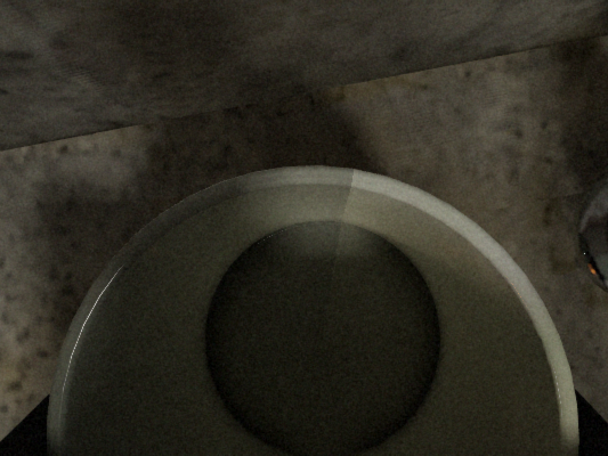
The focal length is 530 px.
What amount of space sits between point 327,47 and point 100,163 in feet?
0.295

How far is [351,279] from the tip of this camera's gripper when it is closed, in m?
0.057

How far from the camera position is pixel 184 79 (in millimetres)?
153

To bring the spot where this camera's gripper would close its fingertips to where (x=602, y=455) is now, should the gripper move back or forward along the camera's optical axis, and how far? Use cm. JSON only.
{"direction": "back", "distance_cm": 3.8}

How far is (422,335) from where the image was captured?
165mm

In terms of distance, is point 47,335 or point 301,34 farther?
point 47,335

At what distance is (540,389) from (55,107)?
0.145 metres

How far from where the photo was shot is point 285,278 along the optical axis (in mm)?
169

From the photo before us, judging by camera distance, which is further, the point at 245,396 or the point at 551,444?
the point at 245,396

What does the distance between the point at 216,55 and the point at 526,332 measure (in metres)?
0.102

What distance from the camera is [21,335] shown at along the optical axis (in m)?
0.184

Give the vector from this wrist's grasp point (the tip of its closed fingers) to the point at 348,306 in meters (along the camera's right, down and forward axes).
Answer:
(0.011, -0.001, 0.054)

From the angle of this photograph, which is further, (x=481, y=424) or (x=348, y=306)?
(x=348, y=306)

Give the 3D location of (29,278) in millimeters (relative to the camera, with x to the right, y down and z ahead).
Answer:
(-93, 17, 185)

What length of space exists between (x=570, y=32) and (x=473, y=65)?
0.104 feet

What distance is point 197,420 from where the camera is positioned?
141mm

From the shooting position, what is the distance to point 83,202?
7.30 inches

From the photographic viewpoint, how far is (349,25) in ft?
0.448

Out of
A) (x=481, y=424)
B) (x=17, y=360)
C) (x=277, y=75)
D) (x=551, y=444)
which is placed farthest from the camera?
(x=17, y=360)

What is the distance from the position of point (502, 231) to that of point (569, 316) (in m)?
0.036

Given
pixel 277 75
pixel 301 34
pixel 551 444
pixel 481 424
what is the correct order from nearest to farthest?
1. pixel 551 444
2. pixel 481 424
3. pixel 301 34
4. pixel 277 75

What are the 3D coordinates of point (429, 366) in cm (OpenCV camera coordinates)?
(3.9, 4.3, 16.5)

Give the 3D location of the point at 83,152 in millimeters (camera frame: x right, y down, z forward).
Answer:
(-76, -26, 187)

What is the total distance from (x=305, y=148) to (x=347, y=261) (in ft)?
0.141

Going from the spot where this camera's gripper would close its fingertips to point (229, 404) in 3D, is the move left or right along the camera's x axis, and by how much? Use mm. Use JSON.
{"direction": "left", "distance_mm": 26}

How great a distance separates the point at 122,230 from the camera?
0.605 feet

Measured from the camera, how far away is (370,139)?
182mm
